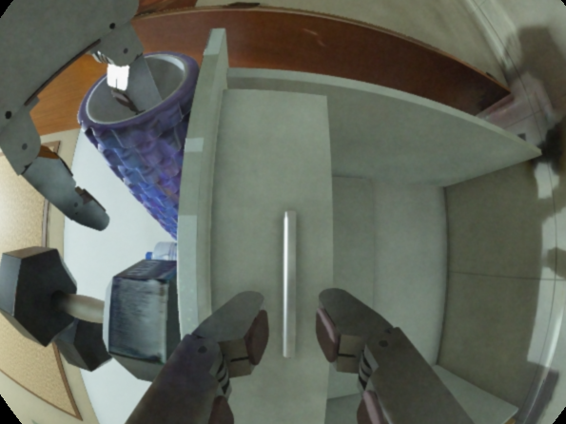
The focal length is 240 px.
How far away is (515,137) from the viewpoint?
31.8 centimetres

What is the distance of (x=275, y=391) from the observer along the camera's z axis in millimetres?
189

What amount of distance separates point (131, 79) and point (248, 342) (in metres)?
0.221

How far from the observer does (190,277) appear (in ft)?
0.523

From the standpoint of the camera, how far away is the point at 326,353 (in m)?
0.124

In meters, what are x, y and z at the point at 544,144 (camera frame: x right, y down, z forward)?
(0.691, -0.171, 0.326)

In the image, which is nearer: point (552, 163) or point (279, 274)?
point (279, 274)

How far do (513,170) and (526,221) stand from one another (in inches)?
6.16

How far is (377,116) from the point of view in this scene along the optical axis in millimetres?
330

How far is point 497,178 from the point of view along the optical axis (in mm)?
518

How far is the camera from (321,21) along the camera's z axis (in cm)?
33.7

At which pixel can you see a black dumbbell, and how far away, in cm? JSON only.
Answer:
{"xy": [32, 286], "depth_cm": 16.6}

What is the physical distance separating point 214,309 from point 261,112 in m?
0.191

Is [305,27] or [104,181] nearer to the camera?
[305,27]

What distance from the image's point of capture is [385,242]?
0.722 meters

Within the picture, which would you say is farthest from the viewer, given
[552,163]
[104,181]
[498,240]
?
[104,181]

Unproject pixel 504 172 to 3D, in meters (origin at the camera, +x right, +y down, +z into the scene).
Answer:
(0.671, -0.115, 0.485)
